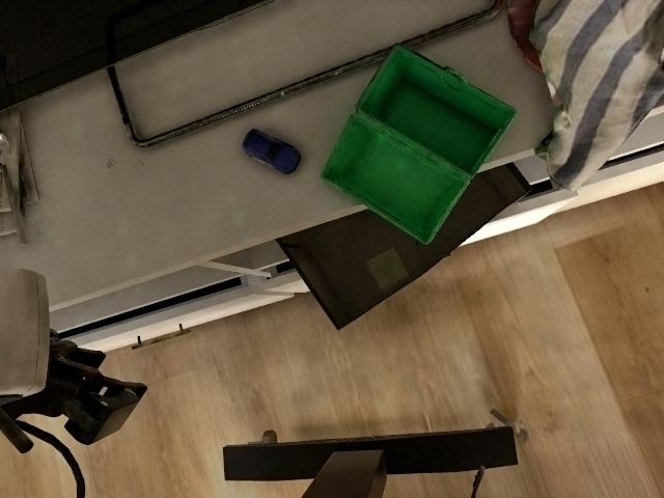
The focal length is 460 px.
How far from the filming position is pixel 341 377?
1.095 meters

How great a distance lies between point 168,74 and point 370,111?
275mm

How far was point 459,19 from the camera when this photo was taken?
52.0 cm

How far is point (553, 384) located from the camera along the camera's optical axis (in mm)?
1006

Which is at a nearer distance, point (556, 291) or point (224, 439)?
point (556, 291)

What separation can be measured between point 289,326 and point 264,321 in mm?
69

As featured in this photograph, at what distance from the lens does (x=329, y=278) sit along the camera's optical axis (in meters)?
0.718

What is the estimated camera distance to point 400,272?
2.297ft

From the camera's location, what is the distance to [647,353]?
979 millimetres

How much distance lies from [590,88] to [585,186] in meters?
0.267

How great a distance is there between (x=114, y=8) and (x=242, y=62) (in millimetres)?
146

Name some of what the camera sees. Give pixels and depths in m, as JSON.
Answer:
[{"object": "note", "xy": [383, 265], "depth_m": 0.705}]

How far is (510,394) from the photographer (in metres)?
1.019

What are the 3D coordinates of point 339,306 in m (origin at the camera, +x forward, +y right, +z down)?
(0.706, 0.012, 0.089)

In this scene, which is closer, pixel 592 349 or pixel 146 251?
pixel 146 251

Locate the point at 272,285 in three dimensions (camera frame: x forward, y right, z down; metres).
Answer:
(0.770, -0.100, 0.062)

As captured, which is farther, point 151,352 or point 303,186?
point 151,352

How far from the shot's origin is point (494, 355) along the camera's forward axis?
3.401 feet
